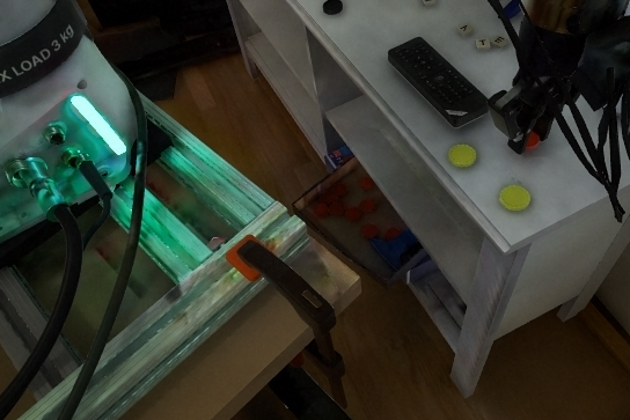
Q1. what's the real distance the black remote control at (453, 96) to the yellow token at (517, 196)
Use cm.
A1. about 15.7 centimeters

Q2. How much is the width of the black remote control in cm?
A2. about 5.8 centimeters

